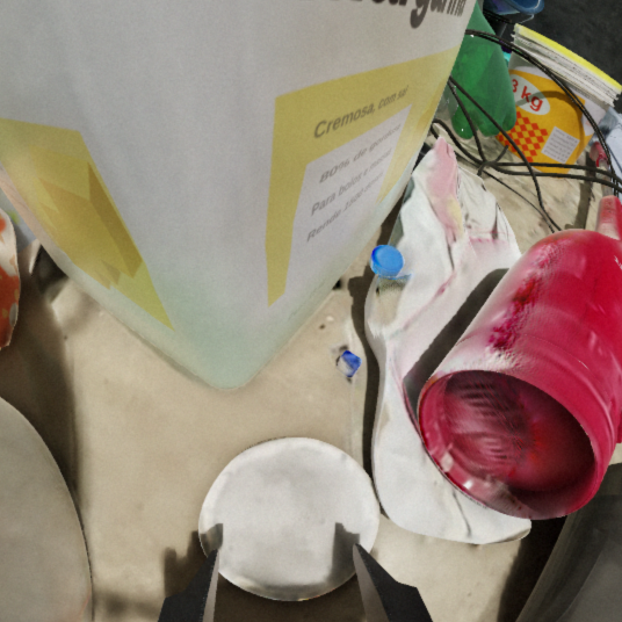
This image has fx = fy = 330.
Estimate the true distance between the black power cord at [470, 33] and the spot at pixel [94, 88]. Give it in inches. Roughly is fine.
17 inches

Q: distance between the spot at pixel [513, 214] and the spot at pixel [131, 456]? Give it in inches. Roughly is fine.
16 inches

How far away does the black power cord at [470, 33] sit from the point where this was shot? Give it in inches. Roughly is fine.
10 inches

Does the spot at pixel [506, 512] appear closer to the camera than the spot at pixel [513, 214] in this picture?
yes

